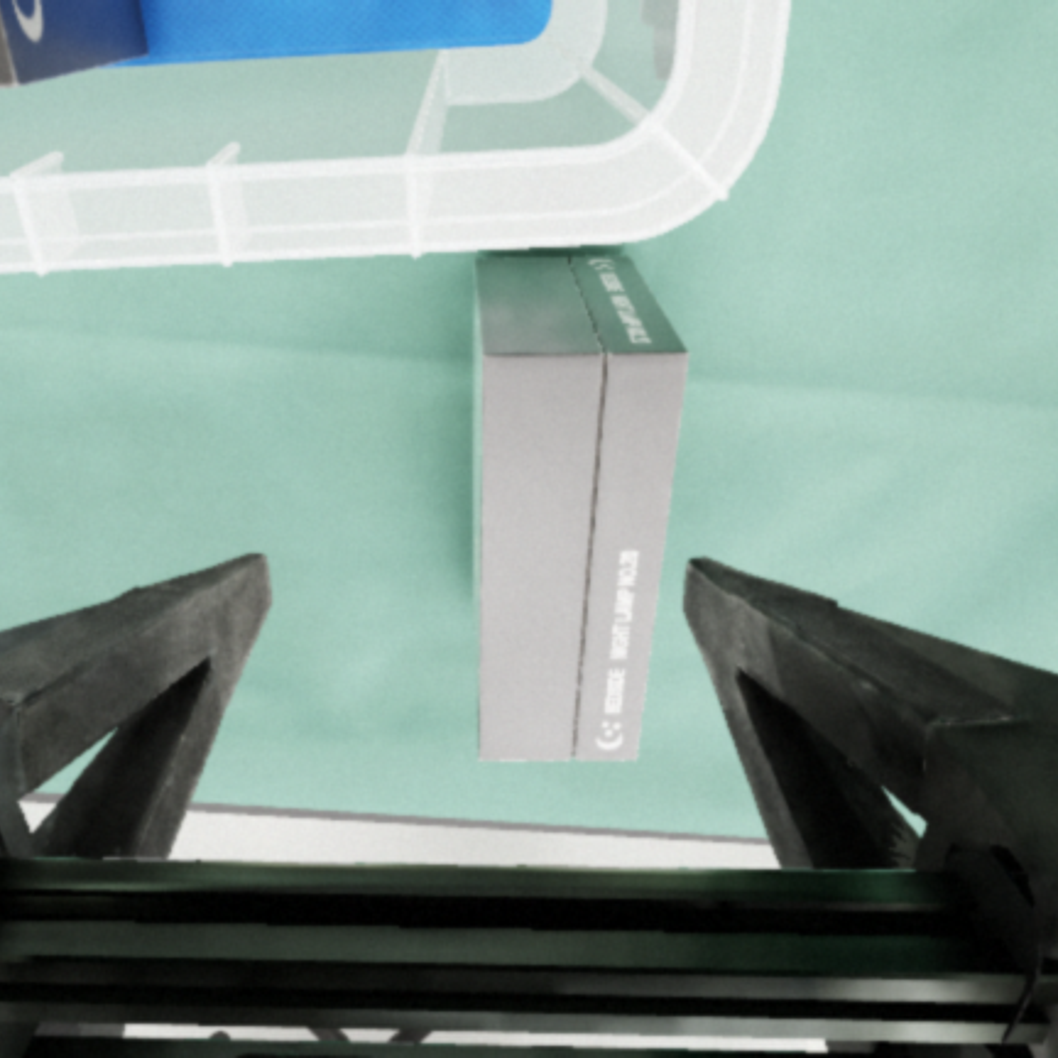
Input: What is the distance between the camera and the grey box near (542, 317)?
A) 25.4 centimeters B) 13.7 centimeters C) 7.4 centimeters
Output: A)
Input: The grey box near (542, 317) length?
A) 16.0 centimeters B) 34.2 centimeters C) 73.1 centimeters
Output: A)
